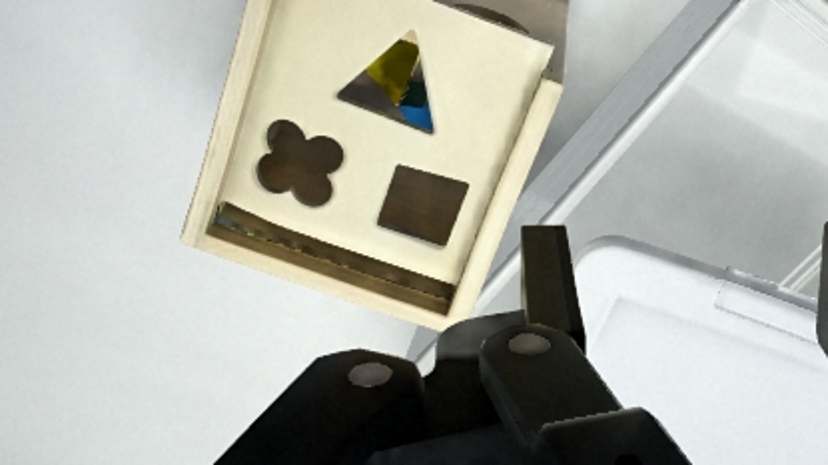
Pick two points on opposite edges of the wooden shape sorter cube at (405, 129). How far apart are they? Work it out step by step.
Physical size ≈ 13.8 cm
Edge pixels: (229, 68), (528, 172)
Size in pixels = sqrt((528 - 229)^2 + (172 - 68)^2) = 317 px
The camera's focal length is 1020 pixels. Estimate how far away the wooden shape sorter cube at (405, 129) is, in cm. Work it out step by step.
Depth = focal length * physical size / size in pixels = 1020 * 13.8 / 317 = 44.4 cm
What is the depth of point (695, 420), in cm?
51.0
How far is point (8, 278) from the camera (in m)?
0.67
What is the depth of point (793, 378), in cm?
49.6
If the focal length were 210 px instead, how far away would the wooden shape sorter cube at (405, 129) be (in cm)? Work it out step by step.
Depth = focal length * physical size / size in pixels = 210 * 13.8 / 317 = 9.1 cm
